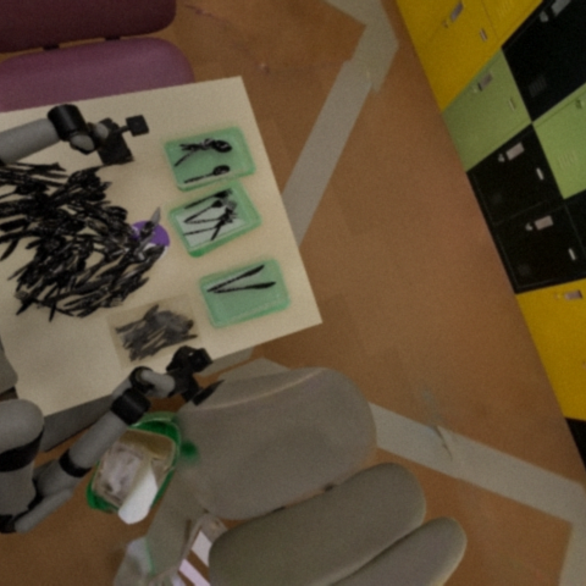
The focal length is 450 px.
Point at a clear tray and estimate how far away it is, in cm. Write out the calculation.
Pixel: (245, 204)
Edge pixels: (172, 229), (250, 195)
Size in the image = √((250 − 172)² + (229 − 195)²) = 85 px
True size ≈ 23.3 cm
Distance = focal length × true size / size in the image = 450 × 23.3 / 85 = 123.4 cm
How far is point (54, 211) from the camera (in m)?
1.175
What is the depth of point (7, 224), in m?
1.140
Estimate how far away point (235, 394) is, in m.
1.502
